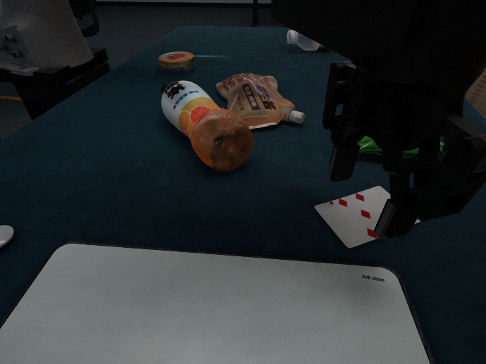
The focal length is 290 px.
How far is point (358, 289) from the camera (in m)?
0.222
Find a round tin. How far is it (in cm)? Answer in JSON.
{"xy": [167, 69], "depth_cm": 61.1}
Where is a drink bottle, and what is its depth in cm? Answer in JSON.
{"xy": [214, 136], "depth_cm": 31.0}
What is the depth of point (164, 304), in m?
0.215
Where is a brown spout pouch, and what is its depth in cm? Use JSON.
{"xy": [264, 97], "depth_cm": 46.0}
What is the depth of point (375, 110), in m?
0.202
